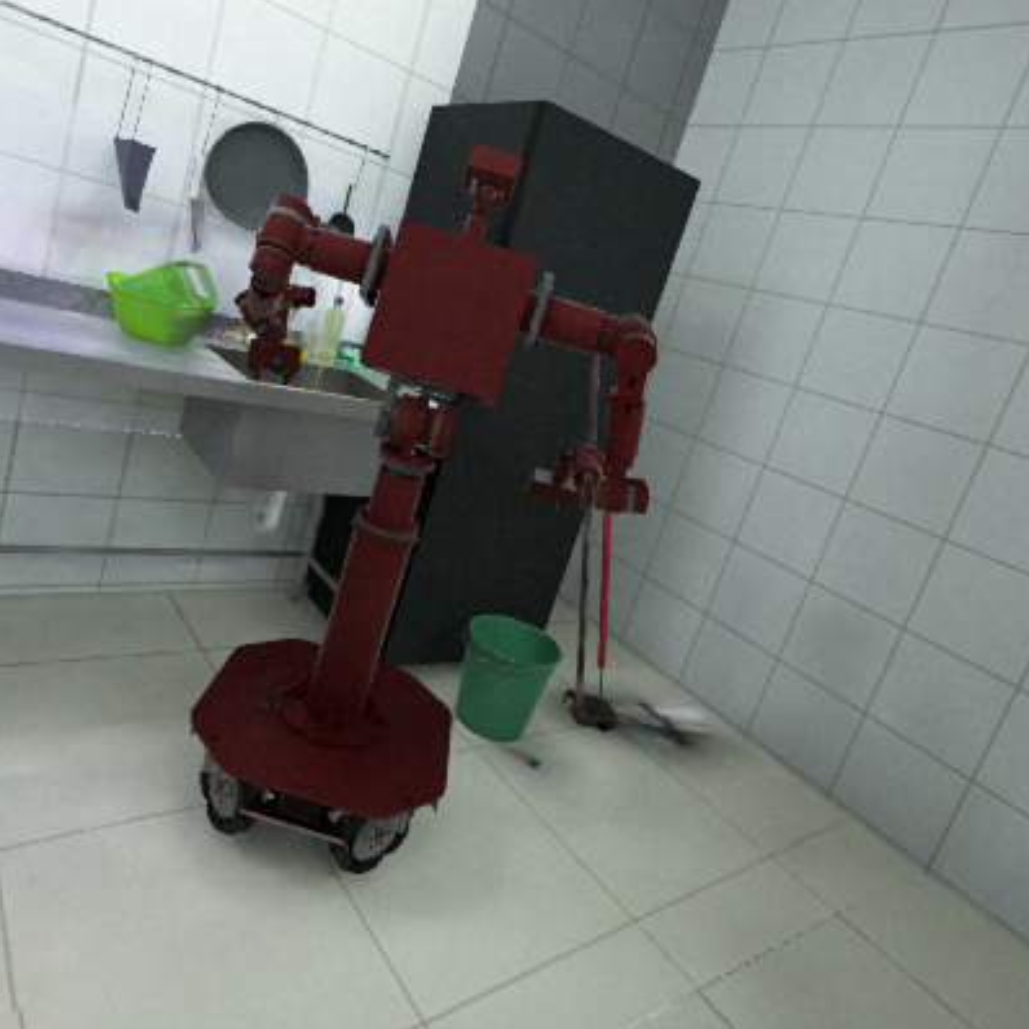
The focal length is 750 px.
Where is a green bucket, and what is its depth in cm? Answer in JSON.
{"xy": [520, 655], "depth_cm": 238.3}
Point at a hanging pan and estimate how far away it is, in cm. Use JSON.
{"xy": [233, 166], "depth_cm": 216.9}
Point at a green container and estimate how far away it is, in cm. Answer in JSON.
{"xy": [187, 321], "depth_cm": 190.7}
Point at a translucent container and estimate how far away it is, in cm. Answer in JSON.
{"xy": [161, 283], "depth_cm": 187.4}
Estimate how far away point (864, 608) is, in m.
2.388
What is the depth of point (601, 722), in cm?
242.8
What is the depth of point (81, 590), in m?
2.343
